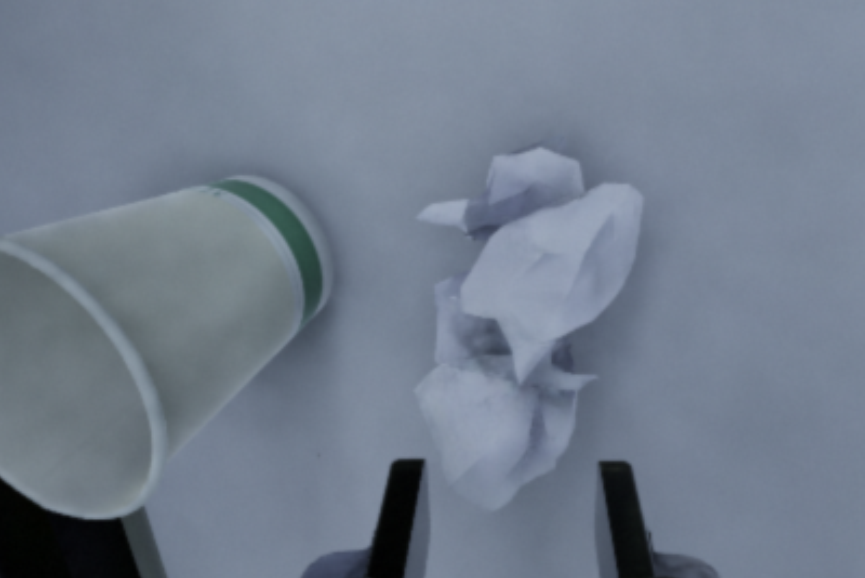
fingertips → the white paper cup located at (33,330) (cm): 18.0
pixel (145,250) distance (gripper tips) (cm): 12.6
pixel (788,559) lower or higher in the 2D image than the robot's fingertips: lower
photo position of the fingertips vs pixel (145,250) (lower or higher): lower
